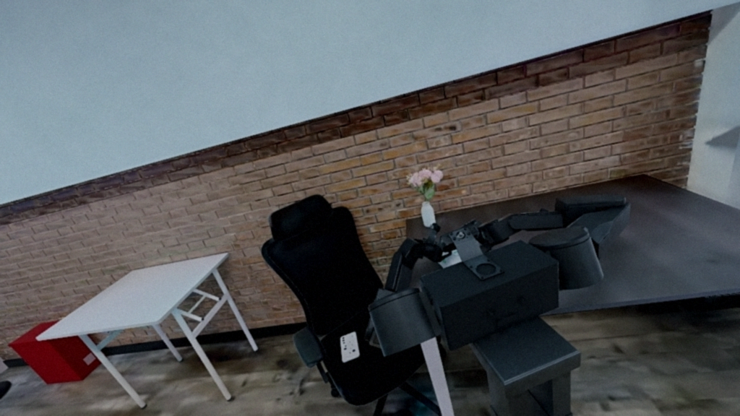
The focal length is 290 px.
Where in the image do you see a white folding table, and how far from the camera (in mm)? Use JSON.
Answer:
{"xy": [118, 303], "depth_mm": 1657}

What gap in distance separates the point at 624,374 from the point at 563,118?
1.24 metres

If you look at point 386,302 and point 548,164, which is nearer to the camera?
point 386,302

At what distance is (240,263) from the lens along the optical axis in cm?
196.0

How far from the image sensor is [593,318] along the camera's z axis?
1632 mm

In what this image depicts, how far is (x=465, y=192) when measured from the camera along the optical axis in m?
1.59

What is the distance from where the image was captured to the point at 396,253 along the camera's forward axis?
1053mm

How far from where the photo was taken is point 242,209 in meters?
1.79

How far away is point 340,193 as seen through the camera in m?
1.68

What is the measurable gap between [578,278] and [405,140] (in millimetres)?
1079

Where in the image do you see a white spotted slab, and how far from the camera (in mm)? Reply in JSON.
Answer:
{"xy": [353, 352], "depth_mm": 1283}

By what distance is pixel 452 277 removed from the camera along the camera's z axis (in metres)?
0.61

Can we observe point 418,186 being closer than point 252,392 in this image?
Yes

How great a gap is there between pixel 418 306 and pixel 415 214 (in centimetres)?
112.1

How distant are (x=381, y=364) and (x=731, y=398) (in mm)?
1416

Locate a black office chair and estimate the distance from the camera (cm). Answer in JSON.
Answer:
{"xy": [320, 276], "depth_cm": 155.4}

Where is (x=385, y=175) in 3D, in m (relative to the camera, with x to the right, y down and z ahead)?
(0.087, -0.184, 1.603)

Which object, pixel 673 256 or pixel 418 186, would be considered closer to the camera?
pixel 673 256

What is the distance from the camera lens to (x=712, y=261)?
0.86 meters

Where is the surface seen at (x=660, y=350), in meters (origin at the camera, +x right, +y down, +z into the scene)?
(1.402, 0.690, 1.385)
